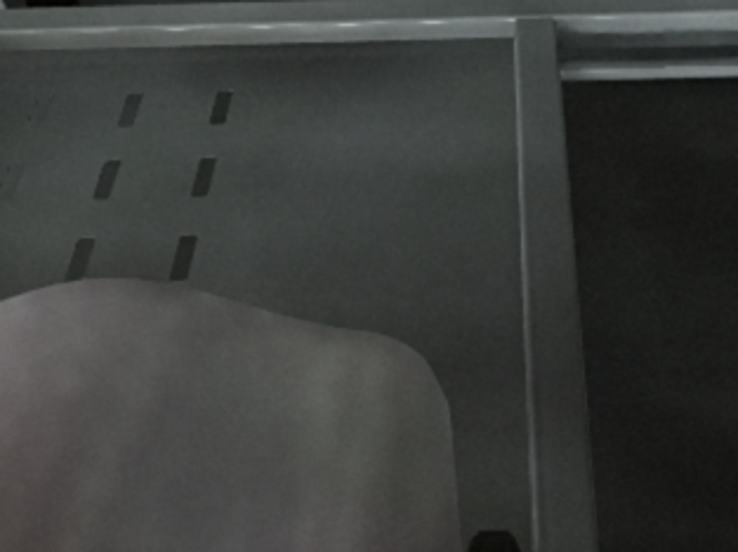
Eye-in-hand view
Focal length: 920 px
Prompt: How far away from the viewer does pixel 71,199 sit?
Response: 0.385 meters

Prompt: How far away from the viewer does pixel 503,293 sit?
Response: 0.330 meters

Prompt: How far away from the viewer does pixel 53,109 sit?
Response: 0.418 meters

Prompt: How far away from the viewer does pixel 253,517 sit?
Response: 0.073 meters

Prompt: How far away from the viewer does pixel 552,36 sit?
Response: 0.391 meters

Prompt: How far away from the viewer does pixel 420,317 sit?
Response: 0.329 meters

